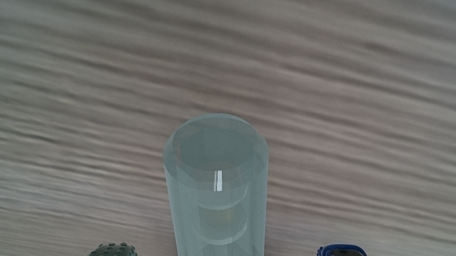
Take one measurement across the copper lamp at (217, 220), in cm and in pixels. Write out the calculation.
Physical size ≈ 2.6 cm
Endpoints: (172, 220), (265, 220)
Size in the image = 265 - 172 = 93 px
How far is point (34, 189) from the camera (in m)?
0.166
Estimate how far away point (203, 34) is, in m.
0.123
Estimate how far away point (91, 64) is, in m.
0.130
